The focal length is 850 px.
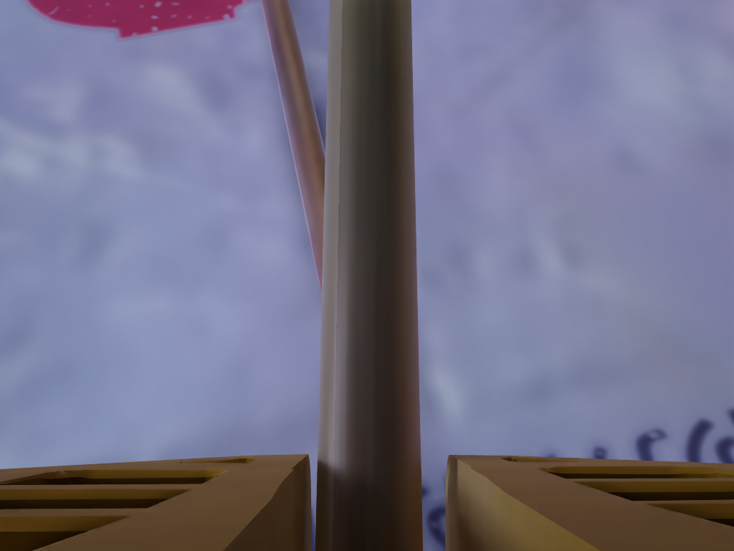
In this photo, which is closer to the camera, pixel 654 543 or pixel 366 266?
pixel 654 543

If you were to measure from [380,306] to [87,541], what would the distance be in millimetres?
45

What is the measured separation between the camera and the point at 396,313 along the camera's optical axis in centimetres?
6.8

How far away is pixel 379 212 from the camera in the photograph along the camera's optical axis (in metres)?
0.07

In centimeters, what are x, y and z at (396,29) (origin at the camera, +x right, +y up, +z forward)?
(0.3, 2.3, 7.8)

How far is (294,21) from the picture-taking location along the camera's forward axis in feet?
0.83

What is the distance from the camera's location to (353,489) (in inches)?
2.47

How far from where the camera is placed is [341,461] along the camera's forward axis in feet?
0.21

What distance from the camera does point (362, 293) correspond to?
0.07 m

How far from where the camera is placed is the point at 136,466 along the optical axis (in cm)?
5.6

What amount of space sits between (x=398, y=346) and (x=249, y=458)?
14 mm

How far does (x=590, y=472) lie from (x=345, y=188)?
0.103 ft

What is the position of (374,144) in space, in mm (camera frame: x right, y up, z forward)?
(1, 11, 73)

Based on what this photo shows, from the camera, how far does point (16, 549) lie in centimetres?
3.0

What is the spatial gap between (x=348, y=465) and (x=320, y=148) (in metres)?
0.16

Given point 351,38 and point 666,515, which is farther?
point 351,38
